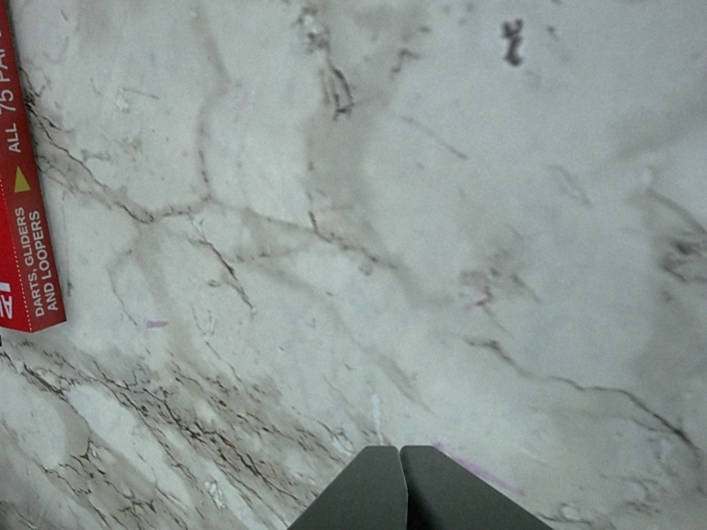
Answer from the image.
1. Along the approach axis only, how far from the fingertips to the spot at pixel <191, 372>? Give it in meters. Format: JSON
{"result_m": 0.136}
2. how far is the spot at pixel <492, 83> off the gripper line vertically in the hand cam
Give it in meters. Format: JSON Positive means down.
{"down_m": -0.039}
3. Is the gripper's aim off the spot at pixel <284, 385> by no more than 0.03 m? Format: JSON
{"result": false}
4. What advance is still needed to bring the fingertips level with the spot at pixel <492, 83>? Give it in meters. Format: JSON
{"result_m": 0.084}
5. Which way should I jog the tool to line it up with the spot at pixel <492, 83>, left or right? Format: JSON
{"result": "right"}
6. How far away along the pointing direction is the spot at pixel <284, 385> from the gripper fingertips? Give it in meters. Format: JSON
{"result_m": 0.113}
7. The gripper needs to line up with the spot at pixel <191, 372>; what side-to-side move does that take? Give it in meters. Format: JSON Count right as positive.
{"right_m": -0.063}
